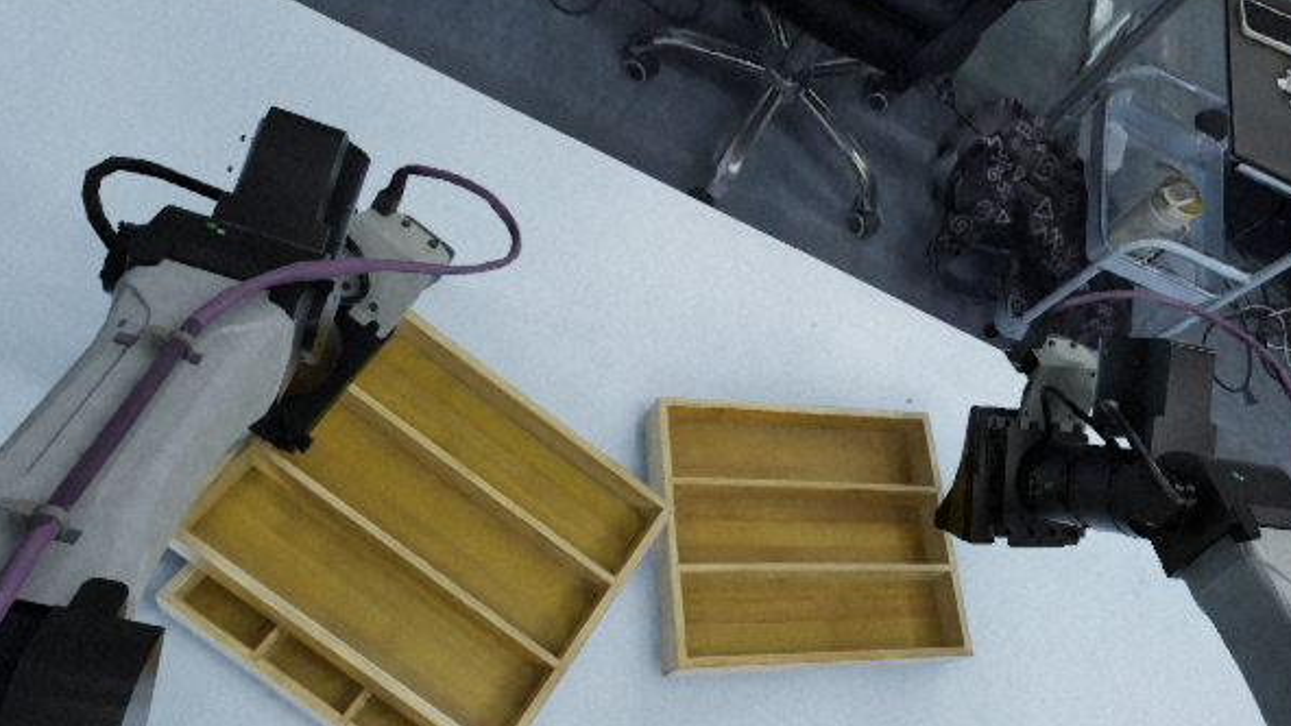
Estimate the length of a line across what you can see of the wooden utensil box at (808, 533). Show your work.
Actual size ≈ 21.5 cm
Edges: (802, 405), (815, 669)
Size in the image = sqrt((815 - 802)^2 + (669 - 405)^2) = 264 px
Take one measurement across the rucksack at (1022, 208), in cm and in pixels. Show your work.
Actual size ≈ 37.3 cm
Edges: (940, 276), (1083, 159)
Size in the image = sqrt((1083 - 940)^2 + (276 - 159)^2) = 185 px
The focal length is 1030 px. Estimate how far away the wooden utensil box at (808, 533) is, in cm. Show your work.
Depth = focal length * actual size / size in the image = 1030 * 21.5 / 264 = 83.9 cm
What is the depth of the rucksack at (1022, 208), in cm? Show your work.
Depth = focal length * actual size / size in the image = 1030 * 37.3 / 185 = 207.7 cm
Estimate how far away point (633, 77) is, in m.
2.00
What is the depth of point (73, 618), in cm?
25.7
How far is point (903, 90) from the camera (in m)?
1.69
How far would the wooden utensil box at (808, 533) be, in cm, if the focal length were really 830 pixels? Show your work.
Depth = focal length * actual size / size in the image = 830 * 21.5 / 264 = 67.6 cm
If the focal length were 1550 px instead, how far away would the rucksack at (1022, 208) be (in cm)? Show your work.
Depth = focal length * actual size / size in the image = 1550 * 37.3 / 185 = 312.5 cm
